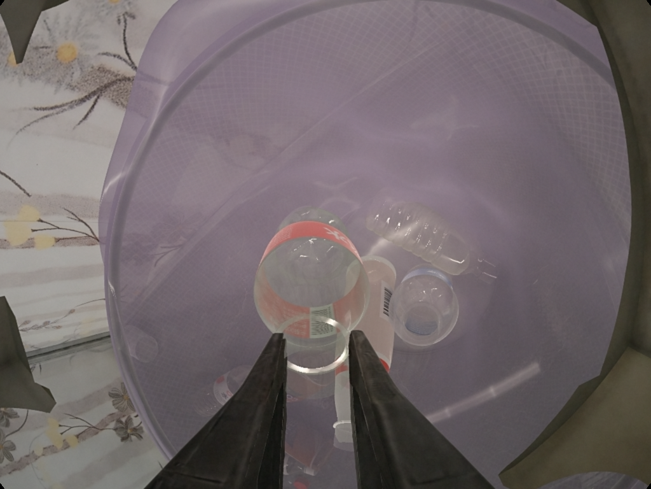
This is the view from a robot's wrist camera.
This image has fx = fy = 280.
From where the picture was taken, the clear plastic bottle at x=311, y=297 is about eleven centimetres away.
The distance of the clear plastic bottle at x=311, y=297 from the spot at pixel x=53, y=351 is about ninety-two centimetres.
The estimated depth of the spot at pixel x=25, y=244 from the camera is twenty-three centimetres.
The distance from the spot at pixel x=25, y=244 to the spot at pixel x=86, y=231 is eleven centimetres.
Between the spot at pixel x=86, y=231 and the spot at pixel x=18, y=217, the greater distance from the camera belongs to the spot at pixel x=86, y=231.
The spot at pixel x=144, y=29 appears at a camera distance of fifteen centimetres.
